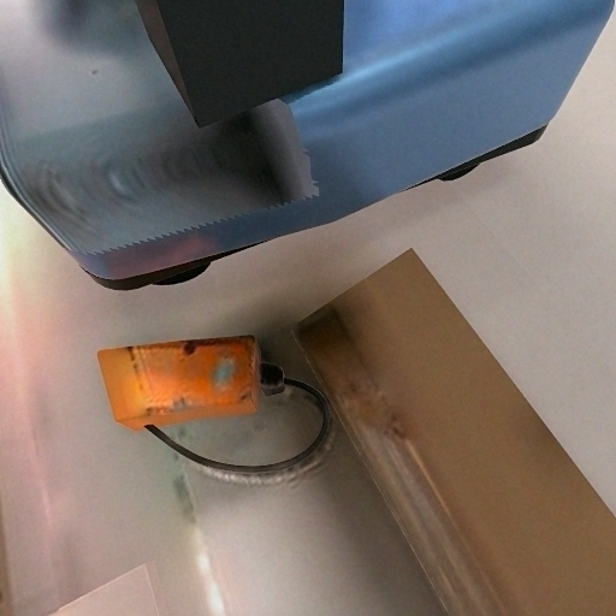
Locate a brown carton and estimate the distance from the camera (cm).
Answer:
[392,384], 56.9 cm

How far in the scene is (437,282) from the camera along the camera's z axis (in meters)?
0.631

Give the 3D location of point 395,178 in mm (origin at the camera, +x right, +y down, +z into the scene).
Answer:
(106, -157, 534)

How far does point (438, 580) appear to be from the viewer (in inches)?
18.63

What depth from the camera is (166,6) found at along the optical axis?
0.291 meters

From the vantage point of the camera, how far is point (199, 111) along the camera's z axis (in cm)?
36.5

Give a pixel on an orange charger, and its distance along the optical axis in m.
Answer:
(175, 395), 0.534 m

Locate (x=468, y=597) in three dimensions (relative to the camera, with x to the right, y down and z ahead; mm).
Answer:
(170, 306, 465)

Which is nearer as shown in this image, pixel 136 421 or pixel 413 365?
pixel 136 421

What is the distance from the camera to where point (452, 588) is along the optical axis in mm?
469

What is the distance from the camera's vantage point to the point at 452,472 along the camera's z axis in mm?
519

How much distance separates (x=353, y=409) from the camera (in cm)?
55.7

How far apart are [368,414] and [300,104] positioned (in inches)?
14.33

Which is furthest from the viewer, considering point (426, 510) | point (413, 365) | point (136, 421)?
point (413, 365)

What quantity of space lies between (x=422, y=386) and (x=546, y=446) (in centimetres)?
15.8

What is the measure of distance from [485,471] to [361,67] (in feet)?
1.504

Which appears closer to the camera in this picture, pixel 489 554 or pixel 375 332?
pixel 489 554

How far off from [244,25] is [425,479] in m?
0.489

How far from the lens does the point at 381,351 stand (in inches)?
23.18
